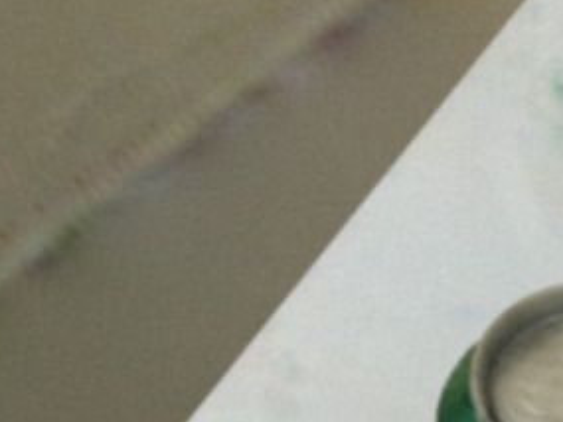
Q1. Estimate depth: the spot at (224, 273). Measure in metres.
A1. 1.35 metres

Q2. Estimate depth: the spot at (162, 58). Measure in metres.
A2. 1.29 metres

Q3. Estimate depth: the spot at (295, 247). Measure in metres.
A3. 1.32 metres

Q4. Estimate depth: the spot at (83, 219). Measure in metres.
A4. 1.38 metres

